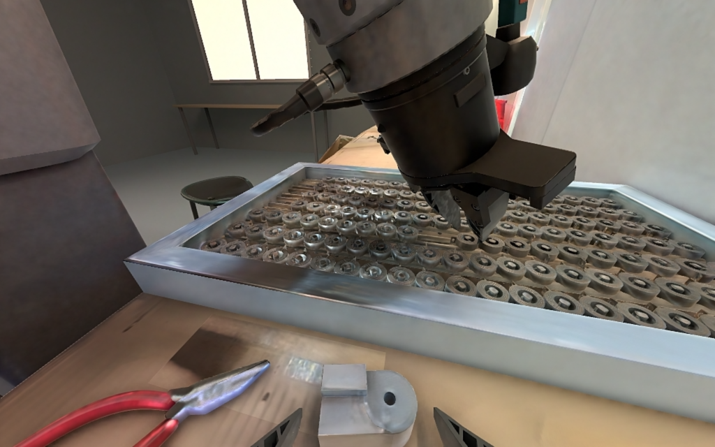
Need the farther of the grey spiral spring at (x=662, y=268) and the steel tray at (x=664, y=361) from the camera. It's the grey spiral spring.
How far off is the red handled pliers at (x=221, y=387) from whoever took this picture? Close to 0.125 m.
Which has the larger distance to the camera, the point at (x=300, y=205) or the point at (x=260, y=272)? the point at (x=300, y=205)
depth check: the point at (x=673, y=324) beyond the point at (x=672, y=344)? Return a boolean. true
